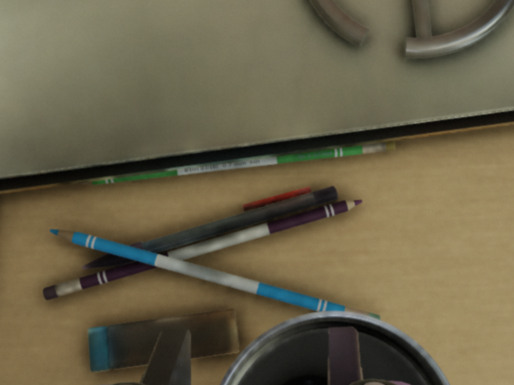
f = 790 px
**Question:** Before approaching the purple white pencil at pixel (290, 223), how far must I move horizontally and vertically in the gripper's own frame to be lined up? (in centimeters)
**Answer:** Shift 1.0 centimeters right and 1.7 centimeters down.

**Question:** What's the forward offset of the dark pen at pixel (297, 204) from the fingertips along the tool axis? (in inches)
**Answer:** Something like 10.0 inches.

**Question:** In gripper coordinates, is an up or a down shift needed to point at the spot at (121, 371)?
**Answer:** Go down.

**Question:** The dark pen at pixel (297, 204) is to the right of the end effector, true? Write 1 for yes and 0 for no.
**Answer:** 1

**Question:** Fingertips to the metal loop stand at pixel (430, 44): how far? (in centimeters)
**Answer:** approx 29.8 centimeters

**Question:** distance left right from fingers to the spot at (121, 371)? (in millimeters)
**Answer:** It's 82 millimeters left.

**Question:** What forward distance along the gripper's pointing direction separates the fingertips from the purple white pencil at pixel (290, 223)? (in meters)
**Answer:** 0.251 meters more.

